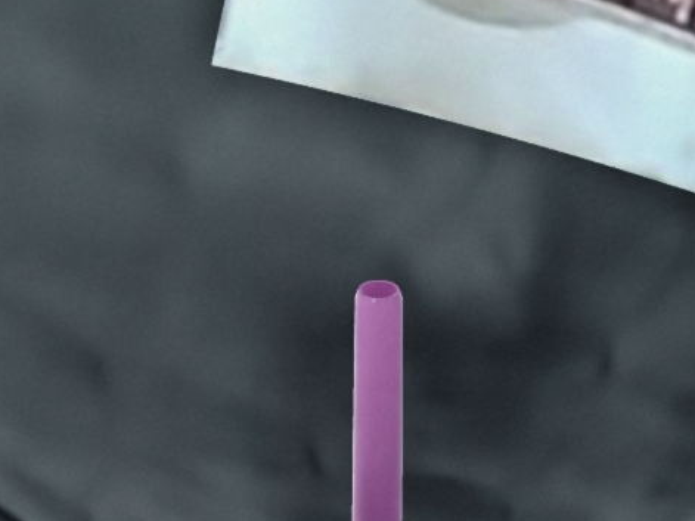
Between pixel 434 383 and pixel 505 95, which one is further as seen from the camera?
pixel 434 383

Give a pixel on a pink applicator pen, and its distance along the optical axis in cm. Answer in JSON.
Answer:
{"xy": [385, 394], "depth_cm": 8.7}

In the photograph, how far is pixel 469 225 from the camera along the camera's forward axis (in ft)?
0.44

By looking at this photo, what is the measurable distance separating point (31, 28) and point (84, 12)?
0.01 meters

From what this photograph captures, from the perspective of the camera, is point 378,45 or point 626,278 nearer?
point 378,45

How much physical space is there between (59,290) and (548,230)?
0.315 ft

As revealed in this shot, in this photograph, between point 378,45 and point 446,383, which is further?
point 446,383

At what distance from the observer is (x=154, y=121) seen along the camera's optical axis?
5.02 inches

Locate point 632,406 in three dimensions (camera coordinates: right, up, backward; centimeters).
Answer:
(6.3, -3.2, -15.3)

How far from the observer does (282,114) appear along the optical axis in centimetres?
12.7

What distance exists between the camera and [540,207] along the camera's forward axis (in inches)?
5.25

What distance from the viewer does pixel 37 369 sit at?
147mm

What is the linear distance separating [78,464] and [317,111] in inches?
3.81

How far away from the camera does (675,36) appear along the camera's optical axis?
0.11 metres

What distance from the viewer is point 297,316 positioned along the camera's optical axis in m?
0.14

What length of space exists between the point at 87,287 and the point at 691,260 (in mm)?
121

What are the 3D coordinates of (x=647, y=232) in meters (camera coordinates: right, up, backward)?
(0.058, 0.006, -0.135)

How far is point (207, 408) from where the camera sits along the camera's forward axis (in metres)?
0.15
